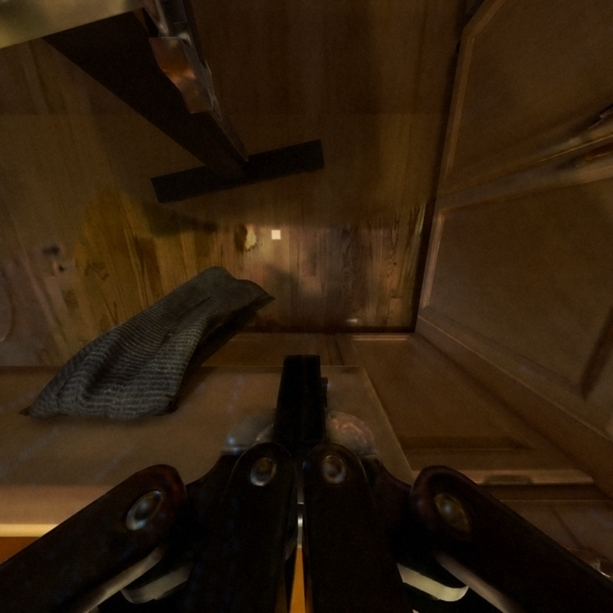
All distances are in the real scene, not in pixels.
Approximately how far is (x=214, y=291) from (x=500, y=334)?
63.4 cm

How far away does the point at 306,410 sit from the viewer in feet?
0.181

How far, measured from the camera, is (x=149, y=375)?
162mm

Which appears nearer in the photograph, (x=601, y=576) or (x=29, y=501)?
(x=601, y=576)

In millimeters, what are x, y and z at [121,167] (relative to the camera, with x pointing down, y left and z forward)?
(-535, 710, 804)

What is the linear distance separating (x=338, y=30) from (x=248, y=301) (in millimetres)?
994

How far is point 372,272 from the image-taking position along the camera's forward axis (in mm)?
923

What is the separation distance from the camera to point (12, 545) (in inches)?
10.29

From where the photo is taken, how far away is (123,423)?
0.156 metres

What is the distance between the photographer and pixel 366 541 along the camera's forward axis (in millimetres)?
30

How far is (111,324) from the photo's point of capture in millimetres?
989

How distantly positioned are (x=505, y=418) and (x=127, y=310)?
4.510 ft

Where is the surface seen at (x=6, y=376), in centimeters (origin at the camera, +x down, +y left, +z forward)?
(7.0, 30.3, 21.1)

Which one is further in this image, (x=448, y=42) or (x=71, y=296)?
(x=71, y=296)

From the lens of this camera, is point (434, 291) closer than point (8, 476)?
No

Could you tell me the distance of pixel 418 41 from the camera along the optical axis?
701mm

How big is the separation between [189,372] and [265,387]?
0.070m

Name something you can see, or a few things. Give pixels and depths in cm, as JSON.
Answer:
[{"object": "grey towel", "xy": [89, 382], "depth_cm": 15.1}]
